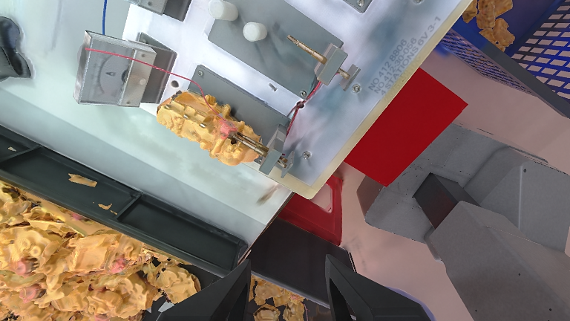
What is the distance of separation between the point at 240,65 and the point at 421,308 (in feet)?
0.864

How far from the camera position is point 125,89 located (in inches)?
9.78

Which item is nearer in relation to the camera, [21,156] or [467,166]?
[21,156]

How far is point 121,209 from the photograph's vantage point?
0.411 m

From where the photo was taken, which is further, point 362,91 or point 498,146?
point 498,146

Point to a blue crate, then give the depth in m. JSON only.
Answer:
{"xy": [521, 18], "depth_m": 0.902}

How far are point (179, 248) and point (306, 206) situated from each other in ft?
2.015

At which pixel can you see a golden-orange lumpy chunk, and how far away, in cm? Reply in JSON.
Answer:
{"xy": [102, 290], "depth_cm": 44.4}

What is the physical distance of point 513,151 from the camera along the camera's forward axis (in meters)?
0.849

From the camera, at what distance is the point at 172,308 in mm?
92

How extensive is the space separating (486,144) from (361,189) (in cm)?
48.6

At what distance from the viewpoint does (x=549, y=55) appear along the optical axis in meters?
0.799

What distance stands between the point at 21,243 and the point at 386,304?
0.497 m

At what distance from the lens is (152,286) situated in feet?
1.582

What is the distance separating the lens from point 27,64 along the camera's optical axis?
358 millimetres

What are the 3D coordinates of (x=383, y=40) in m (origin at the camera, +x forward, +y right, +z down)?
(0.258, 0.100, -0.121)

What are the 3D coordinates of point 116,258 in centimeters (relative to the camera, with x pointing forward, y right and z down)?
(40.3, -26.6, 15.4)

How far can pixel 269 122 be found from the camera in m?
0.295

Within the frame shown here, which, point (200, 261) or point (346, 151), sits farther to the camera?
point (200, 261)
